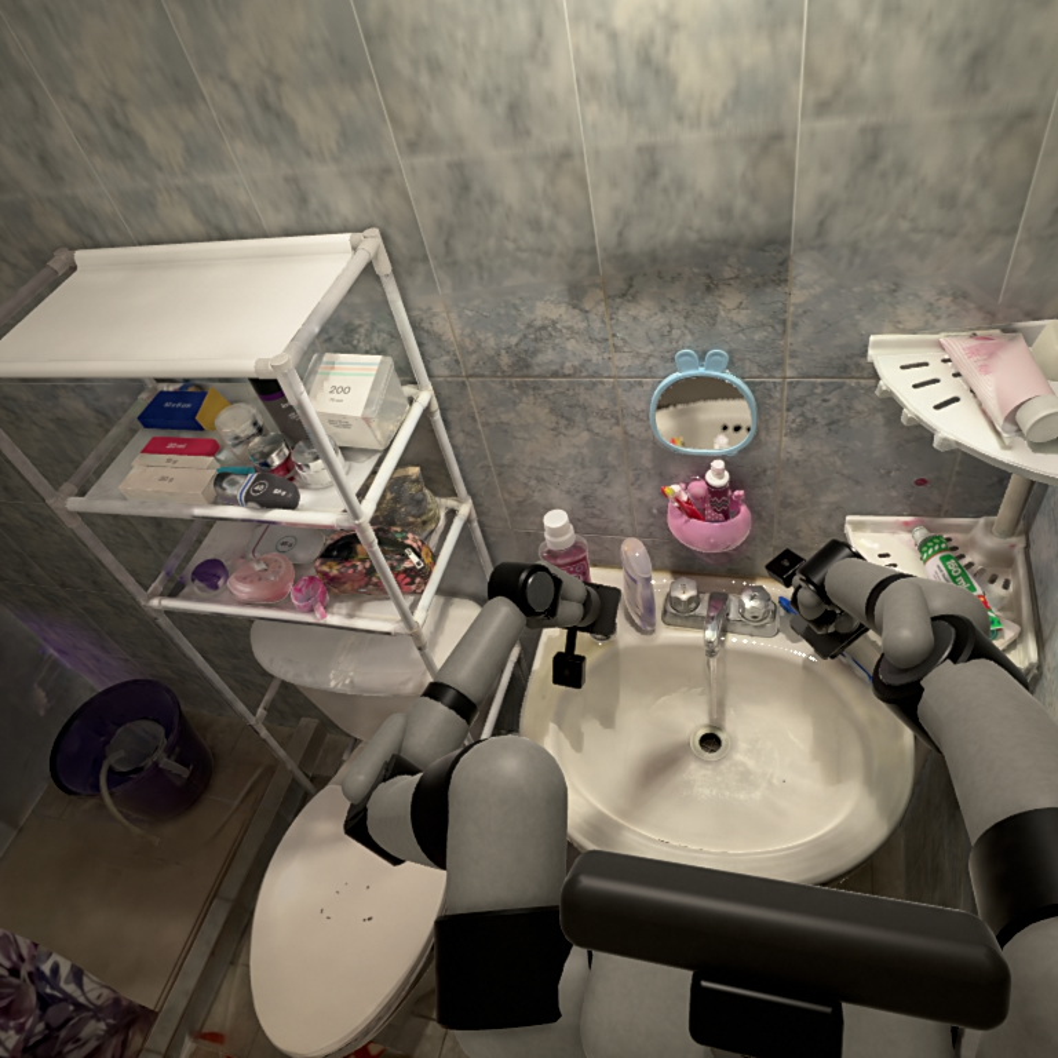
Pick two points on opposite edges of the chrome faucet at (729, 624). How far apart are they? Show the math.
Actual size: about 16.2 cm
Edges: (665, 624), (779, 624)
Apparent size = 779 - 665 = 114 px
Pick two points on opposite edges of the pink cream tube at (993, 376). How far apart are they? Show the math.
Actual size: about 6.9 cm
Edges: (972, 390), (1030, 352)
Apparent size = sqrt((1030 - 972)^2 + (390 - 352)^2) = 69 px
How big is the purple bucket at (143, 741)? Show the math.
Actual size: about 38.6 cm
Edges: (79, 706), (191, 808)
Apparent size = sqrt((191 - 79)^2 + (808 - 706)^2) = 151 px
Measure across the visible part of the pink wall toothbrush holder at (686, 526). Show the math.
Actual size: about 11.0 cm
Edges: (670, 530), (750, 517)
Apparent size = sqrt((750 - 670)^2 + (530 - 517)^2) = 81 px
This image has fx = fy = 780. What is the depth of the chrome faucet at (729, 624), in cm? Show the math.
Depth = focal length * actual size / apparent size = 780 * 16.2 / 114 = 110.8 cm
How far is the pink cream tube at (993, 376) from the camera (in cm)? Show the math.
Depth = focal length * actual size / apparent size = 780 * 6.9 / 69 = 78.0 cm
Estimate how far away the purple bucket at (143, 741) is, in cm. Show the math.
Depth = focal length * actual size / apparent size = 780 * 38.6 / 151 = 199.4 cm
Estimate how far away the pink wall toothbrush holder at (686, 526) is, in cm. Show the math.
Depth = focal length * actual size / apparent size = 780 * 11.0 / 81 = 105.9 cm
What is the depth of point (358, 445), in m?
1.011
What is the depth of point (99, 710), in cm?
203.9
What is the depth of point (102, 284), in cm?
98.1
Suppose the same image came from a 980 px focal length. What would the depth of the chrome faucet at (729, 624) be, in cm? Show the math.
Depth = focal length * actual size / apparent size = 980 * 16.2 / 114 = 139.3 cm
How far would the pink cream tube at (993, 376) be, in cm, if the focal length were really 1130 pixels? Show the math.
Depth = focal length * actual size / apparent size = 1130 * 6.9 / 69 = 113.0 cm
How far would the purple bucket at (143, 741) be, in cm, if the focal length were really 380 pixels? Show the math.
Depth = focal length * actual size / apparent size = 380 * 38.6 / 151 = 97.1 cm
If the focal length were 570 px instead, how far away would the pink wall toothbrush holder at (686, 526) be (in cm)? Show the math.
Depth = focal length * actual size / apparent size = 570 * 11.0 / 81 = 77.4 cm
